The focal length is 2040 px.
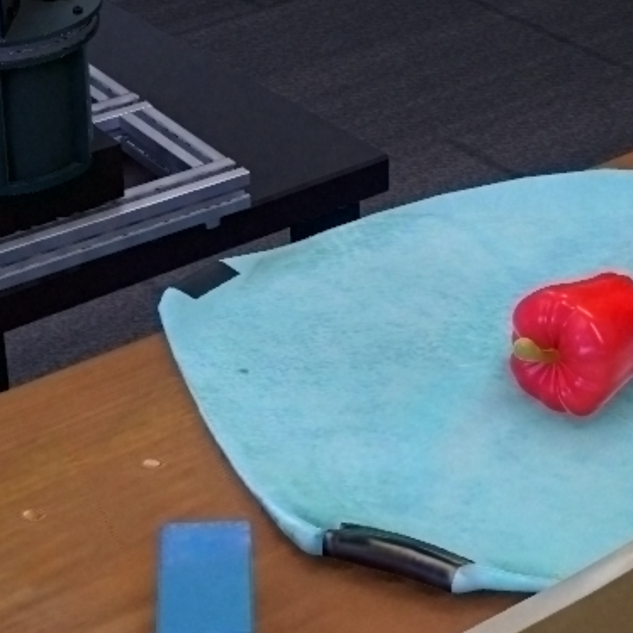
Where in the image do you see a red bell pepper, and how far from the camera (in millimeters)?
(582, 365), 768 millimeters

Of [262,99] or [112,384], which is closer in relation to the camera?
[112,384]

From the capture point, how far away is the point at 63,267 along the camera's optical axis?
94.9 cm

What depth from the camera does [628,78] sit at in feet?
9.03

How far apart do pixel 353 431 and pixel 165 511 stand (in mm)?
83

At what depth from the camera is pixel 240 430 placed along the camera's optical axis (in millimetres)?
783

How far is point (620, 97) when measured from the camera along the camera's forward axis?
8.858 ft

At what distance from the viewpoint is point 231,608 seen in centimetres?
65.0

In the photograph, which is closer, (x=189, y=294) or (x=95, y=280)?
(x=189, y=294)

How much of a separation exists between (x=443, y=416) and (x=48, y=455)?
151 millimetres

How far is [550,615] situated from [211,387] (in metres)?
0.39

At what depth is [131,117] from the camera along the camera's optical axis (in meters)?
1.04

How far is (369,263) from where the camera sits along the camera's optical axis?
0.90 meters

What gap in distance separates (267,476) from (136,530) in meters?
0.05

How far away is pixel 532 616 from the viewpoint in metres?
0.43

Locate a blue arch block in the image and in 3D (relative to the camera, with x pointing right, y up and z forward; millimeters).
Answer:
(189, 560), at (-42, -80, 671)

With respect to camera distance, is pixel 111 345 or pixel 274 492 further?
pixel 111 345

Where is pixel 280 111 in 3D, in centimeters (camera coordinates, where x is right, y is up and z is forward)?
(-1.9, 11.1, 109.9)

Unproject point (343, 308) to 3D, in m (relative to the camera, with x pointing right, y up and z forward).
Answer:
(0.011, 0.004, 0.863)
